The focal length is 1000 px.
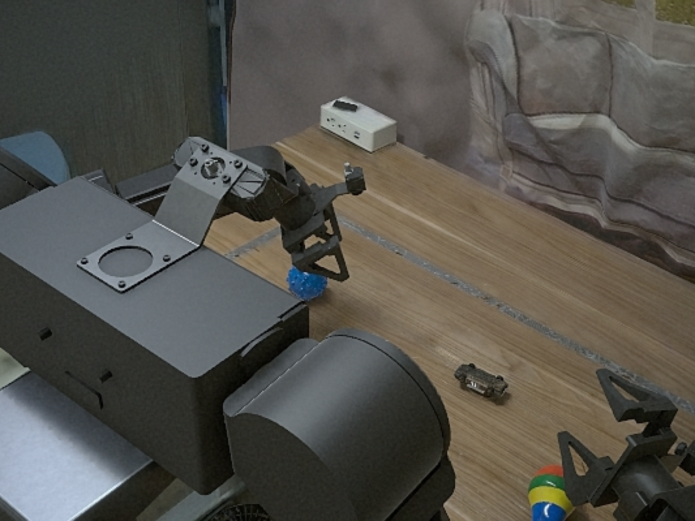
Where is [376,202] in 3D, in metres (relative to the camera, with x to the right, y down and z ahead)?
(0.050, -0.102, 1.749)

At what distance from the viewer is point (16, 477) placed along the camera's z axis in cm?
73.3

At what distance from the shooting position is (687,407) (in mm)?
1358

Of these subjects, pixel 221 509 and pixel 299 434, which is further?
pixel 221 509

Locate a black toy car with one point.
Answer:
[494,384]

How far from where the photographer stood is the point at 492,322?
4.898ft

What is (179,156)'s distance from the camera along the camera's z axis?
0.80m

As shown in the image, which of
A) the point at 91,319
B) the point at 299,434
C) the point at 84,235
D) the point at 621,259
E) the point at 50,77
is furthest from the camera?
the point at 50,77

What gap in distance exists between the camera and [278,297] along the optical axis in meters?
0.72

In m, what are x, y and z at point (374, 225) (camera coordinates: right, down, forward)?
(0.046, -0.058, 1.690)

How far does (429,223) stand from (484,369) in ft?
1.21

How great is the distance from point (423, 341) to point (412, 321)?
0.05m

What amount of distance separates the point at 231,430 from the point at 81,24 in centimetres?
256.8

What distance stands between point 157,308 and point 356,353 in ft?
0.49

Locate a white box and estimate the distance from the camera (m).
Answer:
[372, 136], 1.859 m

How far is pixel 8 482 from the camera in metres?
0.73

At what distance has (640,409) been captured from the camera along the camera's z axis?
39.80 inches

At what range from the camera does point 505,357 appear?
56.31 inches

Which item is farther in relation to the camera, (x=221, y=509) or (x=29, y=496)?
(x=221, y=509)
